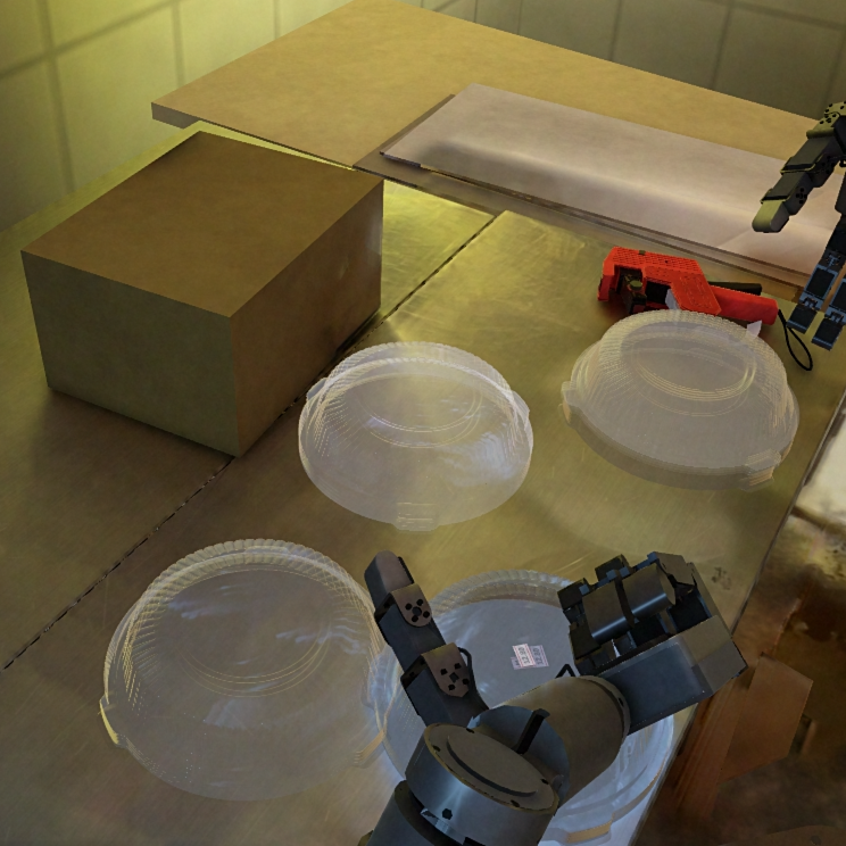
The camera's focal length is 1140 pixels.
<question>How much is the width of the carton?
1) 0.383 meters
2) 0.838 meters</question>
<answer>1)</answer>
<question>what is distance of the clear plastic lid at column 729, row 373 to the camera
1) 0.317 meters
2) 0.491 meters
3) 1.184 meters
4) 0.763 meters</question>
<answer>3)</answer>
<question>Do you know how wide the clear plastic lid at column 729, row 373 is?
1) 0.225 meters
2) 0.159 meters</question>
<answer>1)</answer>
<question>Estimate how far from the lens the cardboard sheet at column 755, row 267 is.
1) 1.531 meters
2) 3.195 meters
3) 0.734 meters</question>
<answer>1)</answer>
